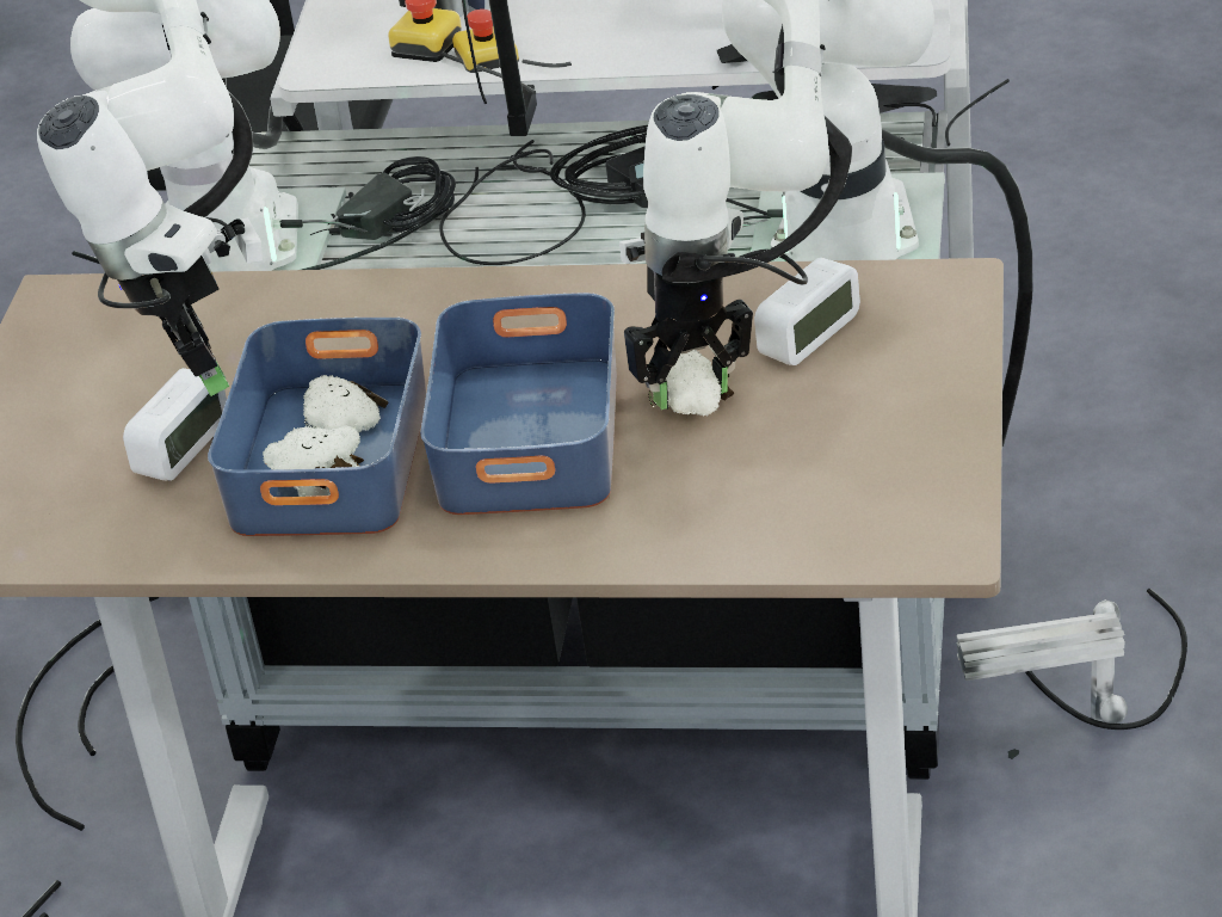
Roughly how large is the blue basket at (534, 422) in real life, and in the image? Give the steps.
Physical size ≈ 20.8 cm
Edges: (425, 407), (615, 400)
Size in the image = sqrt((615 - 425)^2 + (407 - 400)^2) = 190 px
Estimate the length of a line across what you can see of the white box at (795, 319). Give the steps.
Physical size ≈ 14.6 cm
Edges: (758, 351), (855, 270)
Size in the image = sqrt((855 - 758)^2 + (351 - 270)^2) = 126 px
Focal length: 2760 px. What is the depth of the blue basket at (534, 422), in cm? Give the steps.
Depth = focal length * physical size / size in the image = 2760 * 20.8 / 190 = 302.1 cm
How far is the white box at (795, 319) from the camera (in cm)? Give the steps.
Depth = focal length * physical size / size in the image = 2760 * 14.6 / 126 = 319.8 cm
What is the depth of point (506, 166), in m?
3.761
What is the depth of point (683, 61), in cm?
367.1
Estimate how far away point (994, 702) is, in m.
3.951
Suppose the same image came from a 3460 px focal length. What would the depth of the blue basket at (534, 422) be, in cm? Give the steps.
Depth = focal length * physical size / size in the image = 3460 * 20.8 / 190 = 378.8 cm
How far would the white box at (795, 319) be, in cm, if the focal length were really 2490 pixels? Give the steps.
Depth = focal length * physical size / size in the image = 2490 * 14.6 / 126 = 288.5 cm
